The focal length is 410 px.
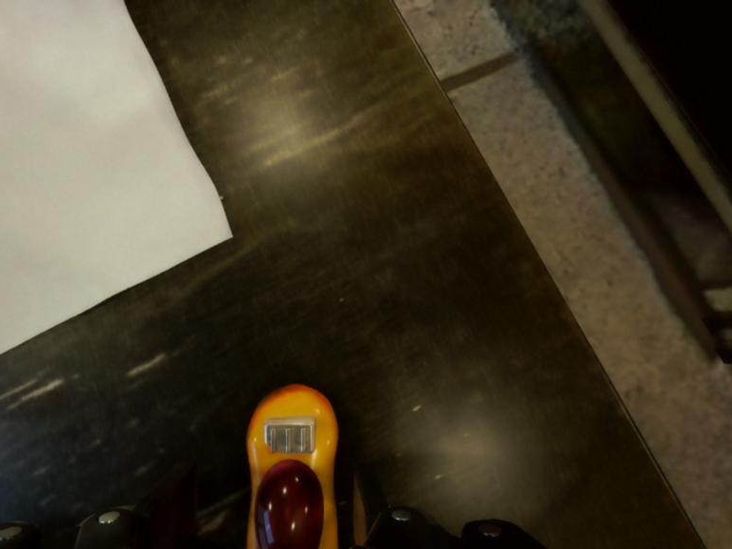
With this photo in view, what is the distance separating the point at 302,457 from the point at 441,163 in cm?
12.1

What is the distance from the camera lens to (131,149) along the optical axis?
0.154m

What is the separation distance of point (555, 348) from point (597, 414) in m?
0.028

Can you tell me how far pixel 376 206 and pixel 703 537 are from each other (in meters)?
0.682

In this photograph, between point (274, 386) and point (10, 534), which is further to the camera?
point (274, 386)

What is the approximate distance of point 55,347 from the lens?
0.145 metres

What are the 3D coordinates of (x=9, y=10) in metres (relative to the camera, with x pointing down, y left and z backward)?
(-0.111, 0.150, -0.155)

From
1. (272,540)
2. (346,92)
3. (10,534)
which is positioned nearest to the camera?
(10,534)

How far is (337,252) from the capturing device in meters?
0.159

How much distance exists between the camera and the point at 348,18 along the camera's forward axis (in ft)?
0.556

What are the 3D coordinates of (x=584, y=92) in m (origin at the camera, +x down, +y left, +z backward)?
(-0.256, -0.303, -0.619)

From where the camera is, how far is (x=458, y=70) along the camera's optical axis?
0.607m

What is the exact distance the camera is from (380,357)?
6.15 inches

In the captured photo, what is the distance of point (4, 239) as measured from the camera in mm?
145

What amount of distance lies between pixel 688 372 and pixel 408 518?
2.114 ft

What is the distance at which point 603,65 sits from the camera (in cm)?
62.6

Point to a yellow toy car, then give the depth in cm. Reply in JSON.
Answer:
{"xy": [294, 455], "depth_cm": 13.5}

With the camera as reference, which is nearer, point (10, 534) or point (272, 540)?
point (10, 534)
